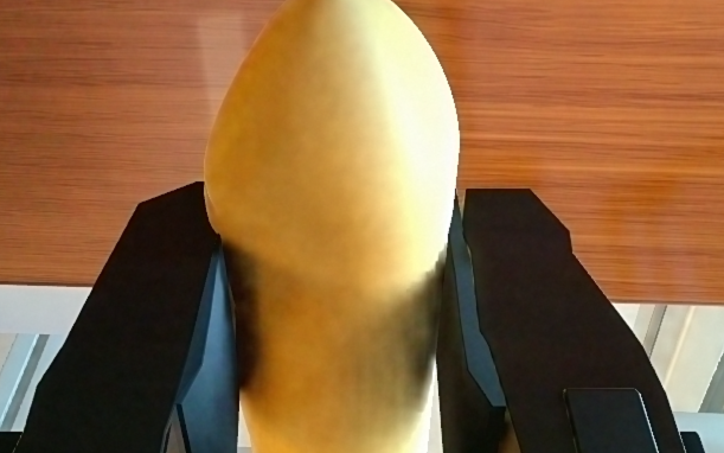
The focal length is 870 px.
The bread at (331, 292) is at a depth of 9.5 centimetres.
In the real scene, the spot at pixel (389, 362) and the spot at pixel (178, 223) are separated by 2.9 centimetres, point to point.
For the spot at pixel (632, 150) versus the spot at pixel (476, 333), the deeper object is the spot at pixel (632, 150).
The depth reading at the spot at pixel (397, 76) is 8.7 centimetres.
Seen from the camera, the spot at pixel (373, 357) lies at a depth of 10.1 centimetres.
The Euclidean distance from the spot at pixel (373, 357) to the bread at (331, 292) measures 1.1 centimetres.
